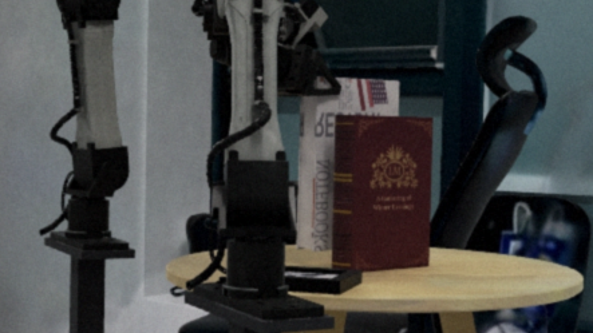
Prompt: What's the camera's distance to the spot at pixel column 275, row 232?
A) 182 cm B) 122 cm
Response: B) 122 cm

Prompt: The dark red hardcover book at column 372, row 232 is how far from the camera?
A) 108 cm B) 165 cm C) 254 cm D) 70 cm
Response: B) 165 cm

Prompt: If you measured from the camera, would the office chair at column 493, row 55 or the spot at pixel column 533, row 309 be closer?
A) the office chair at column 493, row 55 B) the spot at pixel column 533, row 309
Response: A) the office chair at column 493, row 55

Prompt: What depth does the camera see the spot at pixel column 83, row 198 at?
A) 177 cm B) 373 cm C) 84 cm D) 785 cm
Response: A) 177 cm

Prompt: Measure the spot at pixel column 533, row 309 to the office chair at column 493, row 55, straight line.
A) 74 cm B) 104 cm
Response: A) 74 cm

Prompt: Please estimate how far the spot at pixel column 275, row 232 lies from the spot at pixel column 114, row 244.
A) 55 cm B) 29 cm
Response: A) 55 cm

Prompt: More than 200 cm between the camera and the spot at pixel column 394, row 129?
A) Yes B) No
Response: B) No

